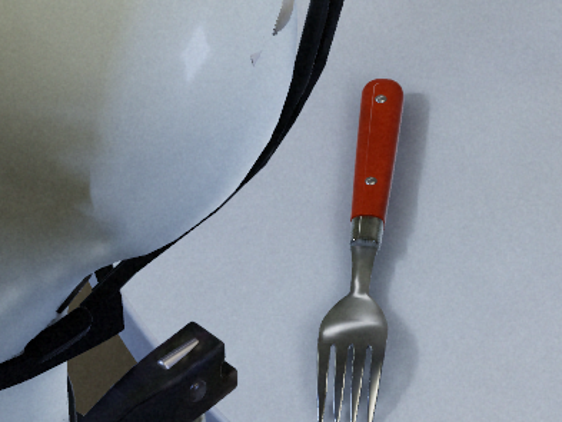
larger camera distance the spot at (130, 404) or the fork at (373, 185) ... fork at (373, 185)
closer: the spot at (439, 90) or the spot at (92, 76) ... spot at (92, 76)
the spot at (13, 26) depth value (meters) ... 0.80
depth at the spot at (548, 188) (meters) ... 1.44
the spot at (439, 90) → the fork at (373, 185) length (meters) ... 0.08
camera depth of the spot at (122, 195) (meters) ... 0.81
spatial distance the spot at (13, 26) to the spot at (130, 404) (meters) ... 0.45
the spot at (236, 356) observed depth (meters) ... 1.38
